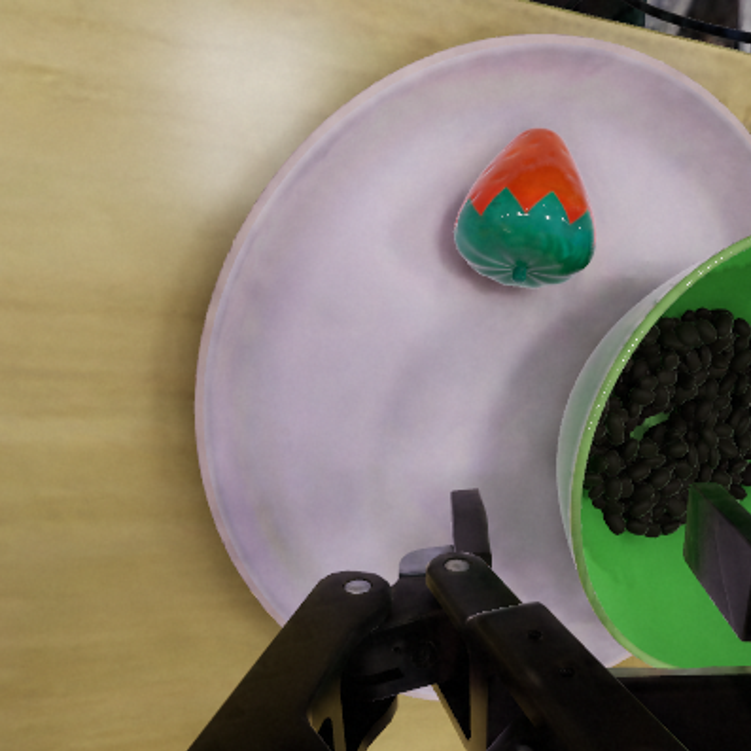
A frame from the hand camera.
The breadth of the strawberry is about 44 millimeters.
